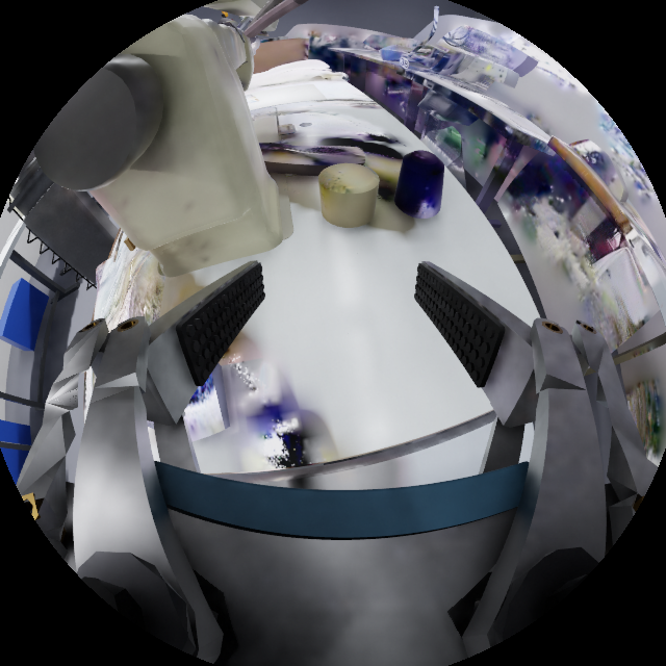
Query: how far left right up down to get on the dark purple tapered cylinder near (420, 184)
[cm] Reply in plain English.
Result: Go 8.3 centimetres to the right and 6.9 centimetres up.
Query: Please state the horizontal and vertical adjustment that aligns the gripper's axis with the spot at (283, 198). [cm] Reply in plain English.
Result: The in-plane displacement from the gripper axis to the spot at (283, 198) amounts to 6.8 centimetres to the left and 5.4 centimetres up.
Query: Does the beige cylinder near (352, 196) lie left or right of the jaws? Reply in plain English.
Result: I'm going with right.
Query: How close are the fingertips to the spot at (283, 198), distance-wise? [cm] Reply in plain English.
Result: About 19.8 centimetres straight-line.
